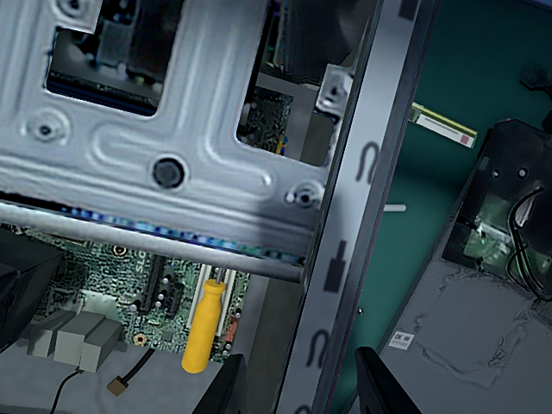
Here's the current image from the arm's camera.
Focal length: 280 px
**What depth does the camera see the black flat electronic box at pixel (473, 237) at (centimetres)? Roughly is fine.**
Approx. 26 cm.

**Compute the norm of the vector from pixel (365, 190) to the yellow screwdriver at pixel (200, 354). [centimetres] Roughly is fine.**
Approx. 19 cm.

**For this image, determine the depth of pixel (492, 158). [centimetres] Roughly is fine.**
Approx. 26 cm.

